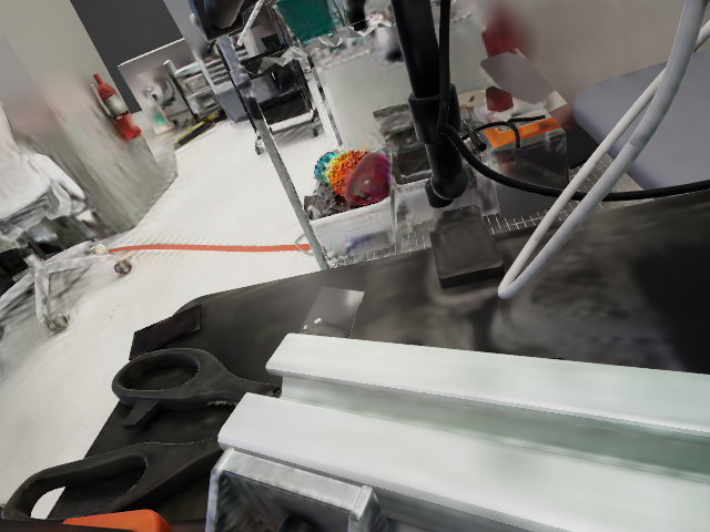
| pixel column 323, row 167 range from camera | 145.6cm. |
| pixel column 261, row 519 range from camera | 11.6cm. |
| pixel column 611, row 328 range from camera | 16.8cm. |
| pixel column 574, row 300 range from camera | 18.4cm. |
